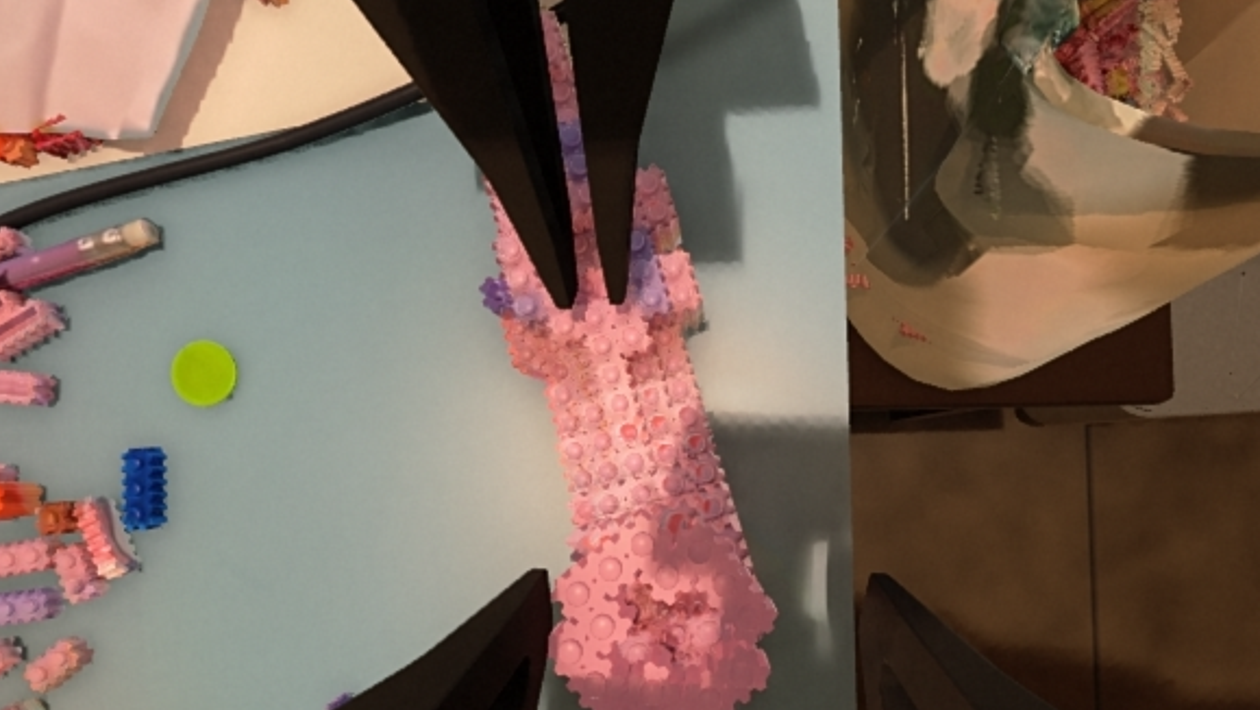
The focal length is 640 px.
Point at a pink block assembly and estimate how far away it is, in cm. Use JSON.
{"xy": [664, 702], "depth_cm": 11.5}
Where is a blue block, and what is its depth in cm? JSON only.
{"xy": [146, 488], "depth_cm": 18.5}
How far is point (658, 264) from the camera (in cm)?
15.6
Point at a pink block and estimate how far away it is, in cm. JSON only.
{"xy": [11, 558], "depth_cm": 18.4}
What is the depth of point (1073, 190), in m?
0.200
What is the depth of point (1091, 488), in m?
0.920
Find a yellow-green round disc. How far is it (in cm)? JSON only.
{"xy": [205, 364], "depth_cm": 19.0}
